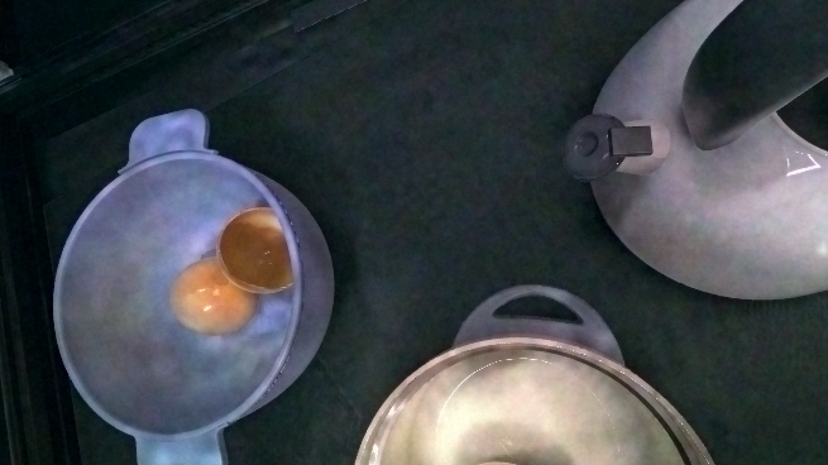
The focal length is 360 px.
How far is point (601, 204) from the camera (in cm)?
15.5
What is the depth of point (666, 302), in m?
0.162
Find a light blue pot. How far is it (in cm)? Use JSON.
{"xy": [133, 330], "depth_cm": 18.2}
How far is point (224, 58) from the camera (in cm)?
22.0
